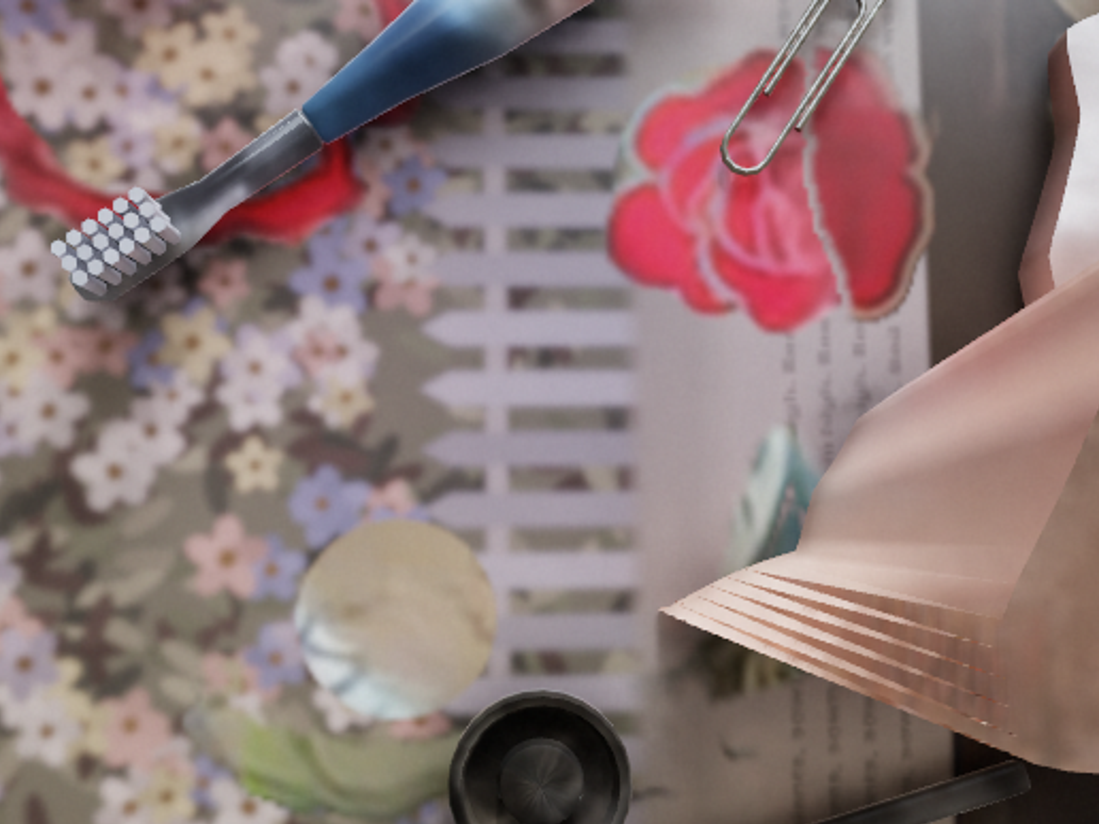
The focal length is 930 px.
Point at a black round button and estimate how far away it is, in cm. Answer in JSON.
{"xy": [518, 776], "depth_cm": 13.2}
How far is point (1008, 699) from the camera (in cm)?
6.9
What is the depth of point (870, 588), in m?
0.093
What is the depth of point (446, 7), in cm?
13.5
